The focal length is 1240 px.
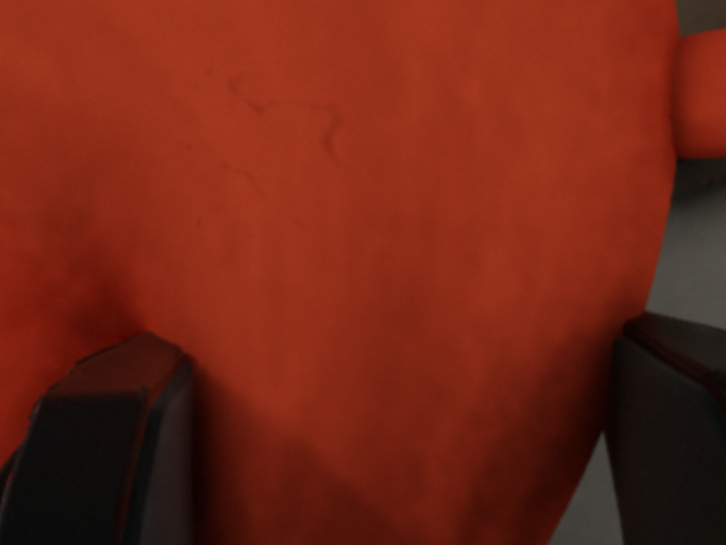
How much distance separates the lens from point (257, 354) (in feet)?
0.285

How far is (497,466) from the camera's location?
0.089 m

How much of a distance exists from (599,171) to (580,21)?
0.44 inches

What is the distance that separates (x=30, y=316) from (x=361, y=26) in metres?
0.042

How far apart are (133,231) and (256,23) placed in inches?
0.78

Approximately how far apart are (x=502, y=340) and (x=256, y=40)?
0.028 metres

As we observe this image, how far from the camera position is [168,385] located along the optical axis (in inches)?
3.28

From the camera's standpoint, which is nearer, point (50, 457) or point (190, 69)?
point (50, 457)

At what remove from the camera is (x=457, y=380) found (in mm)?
86

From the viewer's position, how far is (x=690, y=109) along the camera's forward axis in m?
0.099

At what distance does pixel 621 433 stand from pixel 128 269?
41 mm

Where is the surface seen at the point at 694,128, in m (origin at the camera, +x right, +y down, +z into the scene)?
(0.026, -0.011, 0.099)

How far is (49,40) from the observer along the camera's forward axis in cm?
9.5

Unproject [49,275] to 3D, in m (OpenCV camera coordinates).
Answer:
(-0.027, 0.000, 0.107)

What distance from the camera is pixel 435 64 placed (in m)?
0.087

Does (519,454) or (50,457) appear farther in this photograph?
(519,454)

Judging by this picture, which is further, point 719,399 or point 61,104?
point 61,104

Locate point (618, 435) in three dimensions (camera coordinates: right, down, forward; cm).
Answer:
(2.0, 1.2, 9.6)

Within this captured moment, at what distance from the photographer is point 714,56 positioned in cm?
9.9

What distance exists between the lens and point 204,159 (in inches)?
3.52
